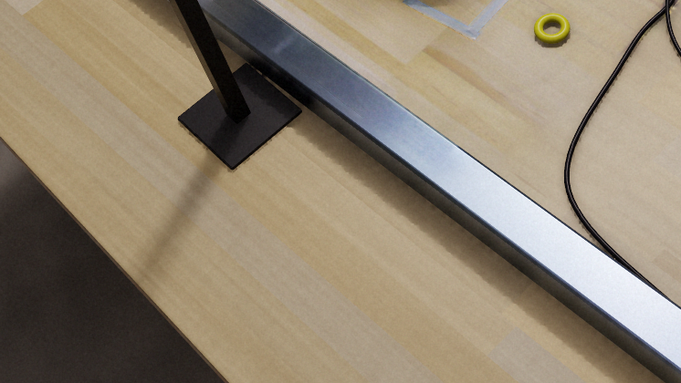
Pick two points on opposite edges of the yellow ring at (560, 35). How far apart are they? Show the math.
True size ≈ 4.0 cm
Edges: (534, 28), (570, 28)
Apparent size = 570 − 534 = 36 px
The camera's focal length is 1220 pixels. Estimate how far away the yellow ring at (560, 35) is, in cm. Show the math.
Depth = focal length × true size ÷ apparent size = 1220 × 4.0 ÷ 36 = 135.6 cm
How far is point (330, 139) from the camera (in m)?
1.30
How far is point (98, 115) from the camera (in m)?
1.36
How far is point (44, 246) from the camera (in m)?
2.22
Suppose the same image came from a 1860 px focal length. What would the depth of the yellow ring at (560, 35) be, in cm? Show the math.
Depth = focal length × true size ÷ apparent size = 1860 × 4.0 ÷ 36 = 206.7 cm
